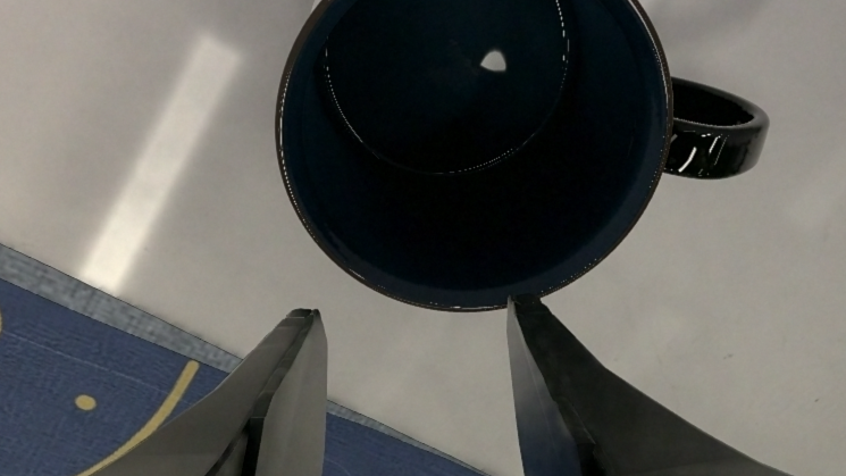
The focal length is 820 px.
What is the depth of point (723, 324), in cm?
32.4
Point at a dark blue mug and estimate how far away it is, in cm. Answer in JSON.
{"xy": [542, 141], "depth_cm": 26.8}
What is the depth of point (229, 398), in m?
0.105
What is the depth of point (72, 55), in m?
0.244
